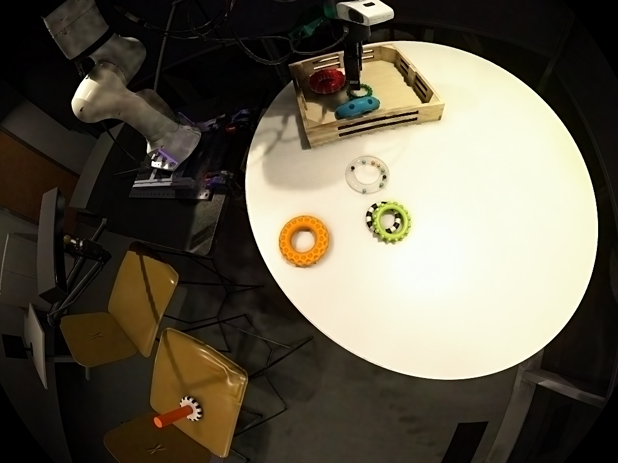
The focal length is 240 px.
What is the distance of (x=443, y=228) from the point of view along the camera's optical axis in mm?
365

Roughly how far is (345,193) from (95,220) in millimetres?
1156

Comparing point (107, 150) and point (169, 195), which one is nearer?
point (169, 195)

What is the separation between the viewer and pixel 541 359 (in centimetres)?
88.0

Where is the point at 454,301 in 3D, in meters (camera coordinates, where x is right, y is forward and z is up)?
(0.237, 0.324, -0.113)

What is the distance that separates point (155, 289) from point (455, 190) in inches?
42.90

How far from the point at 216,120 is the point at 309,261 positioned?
0.575 metres

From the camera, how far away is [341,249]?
15.62 inches

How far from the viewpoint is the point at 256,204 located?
0.465 m

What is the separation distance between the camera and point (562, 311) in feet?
0.812

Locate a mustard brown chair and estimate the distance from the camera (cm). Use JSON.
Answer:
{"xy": [183, 357], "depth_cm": 72.5}

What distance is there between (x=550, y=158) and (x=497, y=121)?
0.168m

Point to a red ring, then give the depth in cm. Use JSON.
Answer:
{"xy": [326, 89], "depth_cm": 50.3}

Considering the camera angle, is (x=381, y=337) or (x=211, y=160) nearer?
(x=381, y=337)

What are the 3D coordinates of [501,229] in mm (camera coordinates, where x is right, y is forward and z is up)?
(354, 334, 4)

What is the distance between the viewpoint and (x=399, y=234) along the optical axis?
36.9 cm

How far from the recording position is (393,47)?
0.474 m

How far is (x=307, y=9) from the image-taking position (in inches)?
13.12

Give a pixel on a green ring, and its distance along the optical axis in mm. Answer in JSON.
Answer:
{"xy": [399, 234], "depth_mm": 369}

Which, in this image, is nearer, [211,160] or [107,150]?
[211,160]
